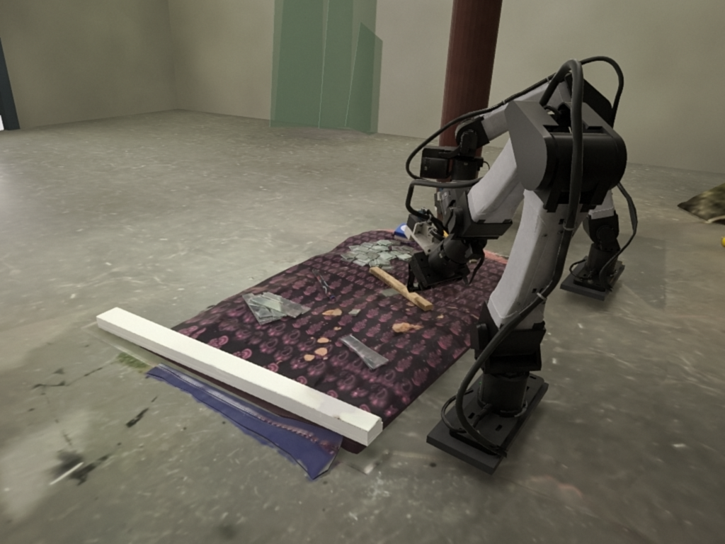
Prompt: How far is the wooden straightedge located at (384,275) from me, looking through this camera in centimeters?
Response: 116.2 centimetres

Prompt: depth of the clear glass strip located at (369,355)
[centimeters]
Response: 88.6 centimetres

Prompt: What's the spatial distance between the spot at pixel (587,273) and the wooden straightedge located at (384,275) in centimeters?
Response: 47.0 centimetres

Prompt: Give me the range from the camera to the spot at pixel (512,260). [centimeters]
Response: 64.9 centimetres

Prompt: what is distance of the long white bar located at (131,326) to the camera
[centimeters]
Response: 93.4 centimetres

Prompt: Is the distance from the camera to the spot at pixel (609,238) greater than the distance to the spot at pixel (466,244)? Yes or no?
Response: Yes

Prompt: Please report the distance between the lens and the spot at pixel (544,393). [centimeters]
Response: 80.0 centimetres

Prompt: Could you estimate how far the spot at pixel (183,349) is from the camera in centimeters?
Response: 86.2 centimetres

